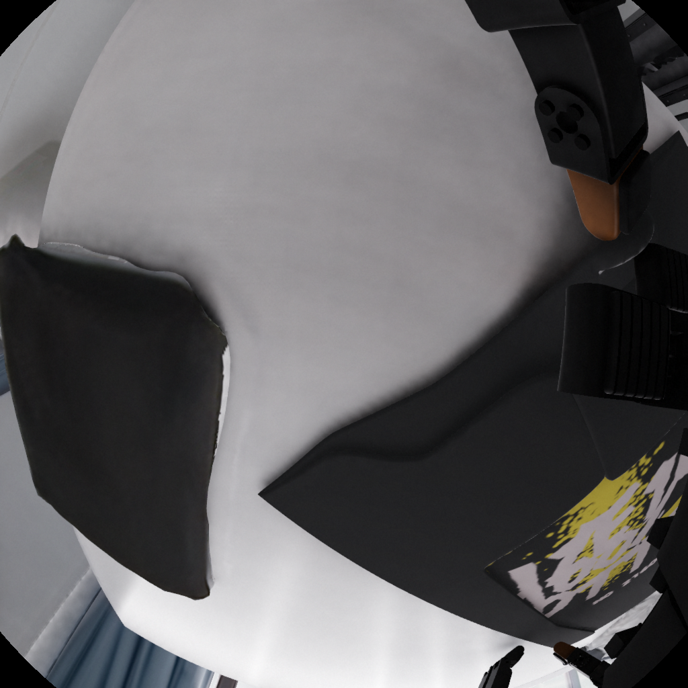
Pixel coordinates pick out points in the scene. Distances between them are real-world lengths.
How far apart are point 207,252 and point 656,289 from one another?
0.166m

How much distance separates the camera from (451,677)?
0.894ft

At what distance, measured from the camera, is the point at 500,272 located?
0.104 metres

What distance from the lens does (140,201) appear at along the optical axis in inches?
4.33

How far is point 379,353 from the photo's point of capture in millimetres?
119

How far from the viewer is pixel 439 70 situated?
8.2 cm

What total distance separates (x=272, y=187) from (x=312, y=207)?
0.018 meters

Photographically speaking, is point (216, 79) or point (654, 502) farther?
point (654, 502)

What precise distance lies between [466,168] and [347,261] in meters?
0.057

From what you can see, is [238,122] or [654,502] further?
[654,502]

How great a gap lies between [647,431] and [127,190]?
0.291m

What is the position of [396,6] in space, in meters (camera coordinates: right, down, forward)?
(0.022, -0.142, 0.072)

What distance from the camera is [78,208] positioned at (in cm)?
11.3

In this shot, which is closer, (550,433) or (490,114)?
(490,114)

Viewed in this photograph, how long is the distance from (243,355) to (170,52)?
0.158 metres

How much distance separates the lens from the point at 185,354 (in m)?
0.116

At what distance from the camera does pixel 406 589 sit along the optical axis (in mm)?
159

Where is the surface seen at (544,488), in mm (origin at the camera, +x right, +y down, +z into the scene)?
(99, 71, 119)

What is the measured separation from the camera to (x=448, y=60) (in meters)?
0.080

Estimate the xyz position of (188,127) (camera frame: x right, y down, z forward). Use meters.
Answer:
(-0.067, -0.093, 0.098)

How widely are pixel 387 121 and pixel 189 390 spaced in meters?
0.133
